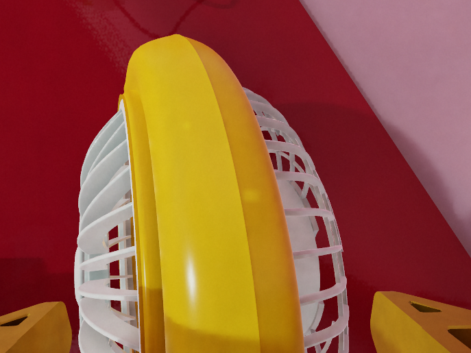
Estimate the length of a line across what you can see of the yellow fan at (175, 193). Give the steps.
Real size: about 10.3 cm
Edges: (79, 193), (327, 193)
Size in pixels = 327 - 79 = 248 px
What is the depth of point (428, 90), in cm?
32.0
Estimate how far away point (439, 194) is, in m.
0.391
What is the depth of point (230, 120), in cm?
9.9
